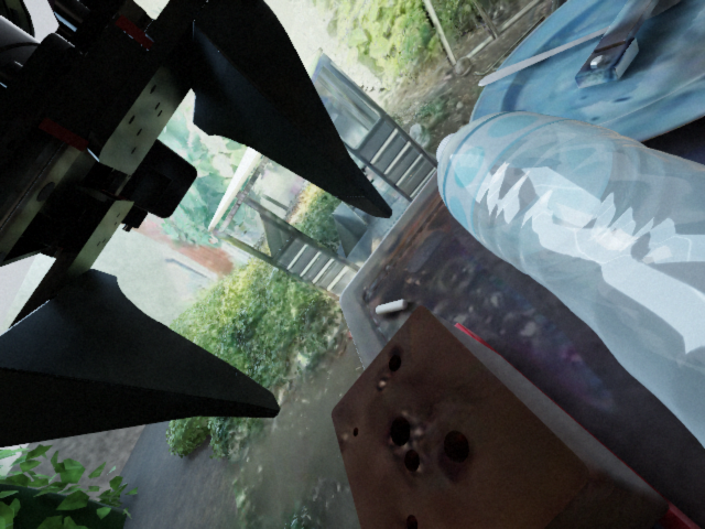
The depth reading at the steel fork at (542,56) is 25 centimeters.
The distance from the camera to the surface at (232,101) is 9 centimeters.
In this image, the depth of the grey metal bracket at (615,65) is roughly 19 centimeters.
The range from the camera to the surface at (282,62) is 8 centimeters.
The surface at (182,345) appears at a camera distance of 11 centimeters.
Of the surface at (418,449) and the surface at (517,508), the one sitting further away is the surface at (418,449).
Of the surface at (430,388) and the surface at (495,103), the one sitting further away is the surface at (495,103).
